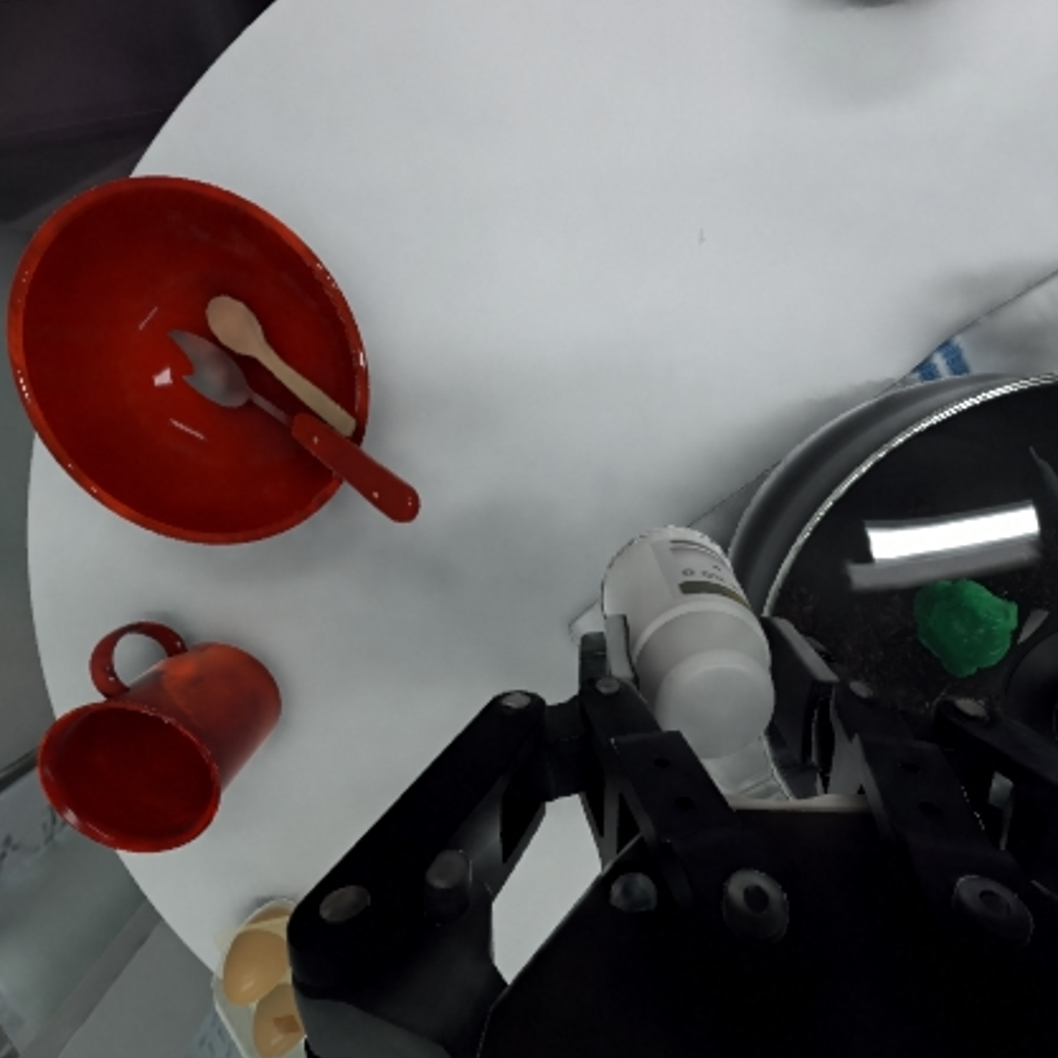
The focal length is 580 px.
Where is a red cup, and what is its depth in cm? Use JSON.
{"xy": [168, 790], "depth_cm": 34.0}
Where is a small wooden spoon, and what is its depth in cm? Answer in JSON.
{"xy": [229, 328], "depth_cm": 30.0}
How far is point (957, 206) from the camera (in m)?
0.301
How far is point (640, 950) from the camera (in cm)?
6.7
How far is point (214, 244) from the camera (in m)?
0.283
